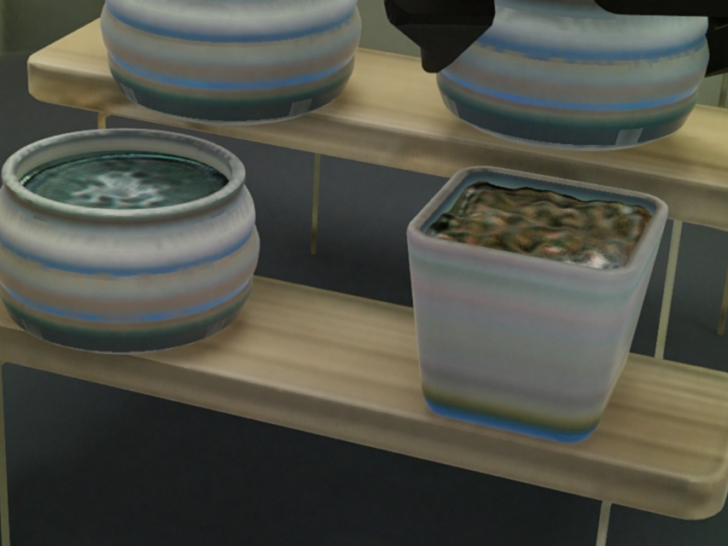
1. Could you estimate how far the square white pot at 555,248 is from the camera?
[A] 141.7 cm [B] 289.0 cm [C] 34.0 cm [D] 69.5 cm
[C]
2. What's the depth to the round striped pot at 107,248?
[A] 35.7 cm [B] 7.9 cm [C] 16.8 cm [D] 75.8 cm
[A]
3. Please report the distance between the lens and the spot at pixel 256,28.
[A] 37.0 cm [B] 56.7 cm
[A]
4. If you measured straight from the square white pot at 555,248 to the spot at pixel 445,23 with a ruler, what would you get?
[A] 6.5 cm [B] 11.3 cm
[A]
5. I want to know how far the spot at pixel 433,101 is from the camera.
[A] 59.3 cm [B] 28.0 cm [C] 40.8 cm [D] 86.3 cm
[C]
